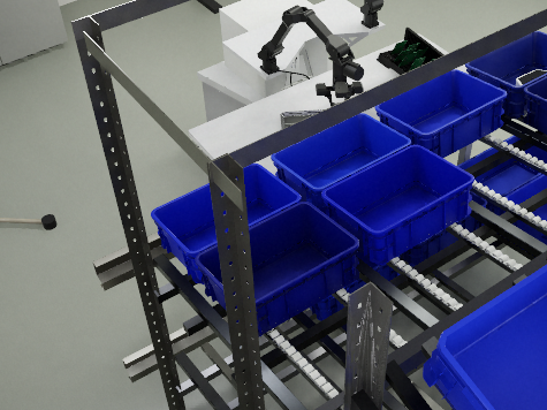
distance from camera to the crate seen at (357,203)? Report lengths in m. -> 2.62
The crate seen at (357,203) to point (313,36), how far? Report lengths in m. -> 1.23
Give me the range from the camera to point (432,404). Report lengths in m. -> 2.66
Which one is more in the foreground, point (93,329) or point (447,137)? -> point (447,137)
